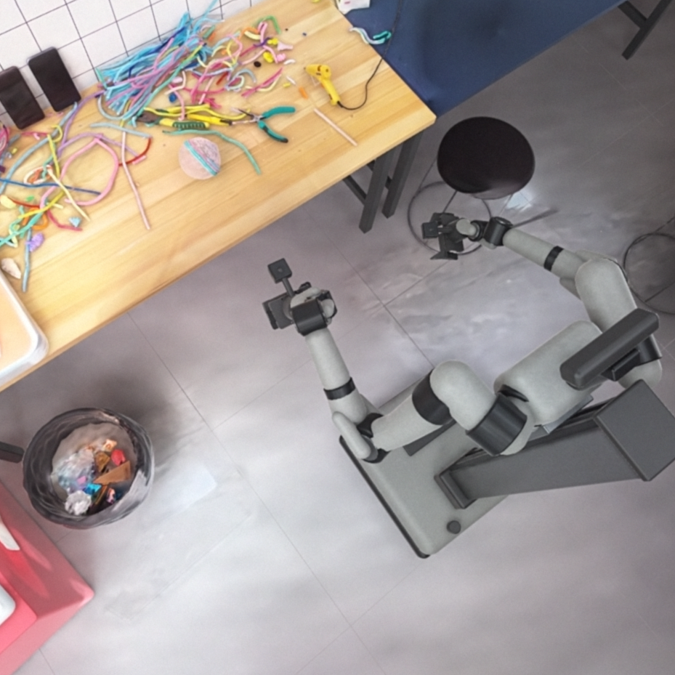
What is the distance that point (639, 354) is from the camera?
2.914 feet

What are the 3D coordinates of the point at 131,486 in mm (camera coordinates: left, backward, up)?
(598, -1722, -433)

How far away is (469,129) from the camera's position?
2006 millimetres

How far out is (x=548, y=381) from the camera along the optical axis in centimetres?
100.0

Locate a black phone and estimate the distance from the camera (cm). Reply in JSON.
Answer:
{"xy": [23, 117], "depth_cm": 151.2}

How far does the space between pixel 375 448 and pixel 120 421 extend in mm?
933

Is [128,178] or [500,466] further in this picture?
[128,178]

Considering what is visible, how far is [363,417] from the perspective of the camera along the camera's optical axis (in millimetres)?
1210

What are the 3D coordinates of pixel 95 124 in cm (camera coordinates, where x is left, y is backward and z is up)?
(63.8, -155.1, 56.1)

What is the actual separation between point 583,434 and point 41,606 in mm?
1365

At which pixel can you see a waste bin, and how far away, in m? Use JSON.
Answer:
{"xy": [73, 469], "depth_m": 1.797}

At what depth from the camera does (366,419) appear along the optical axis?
1207mm

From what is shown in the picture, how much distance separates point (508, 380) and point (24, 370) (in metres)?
1.059

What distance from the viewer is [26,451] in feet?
5.636

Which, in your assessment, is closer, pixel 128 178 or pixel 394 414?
pixel 394 414

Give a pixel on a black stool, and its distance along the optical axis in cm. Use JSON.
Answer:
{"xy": [472, 169], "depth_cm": 195.2}

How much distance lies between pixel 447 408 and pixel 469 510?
100.1 centimetres

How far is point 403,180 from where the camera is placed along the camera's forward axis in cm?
215.2

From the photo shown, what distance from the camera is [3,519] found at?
68.59 inches
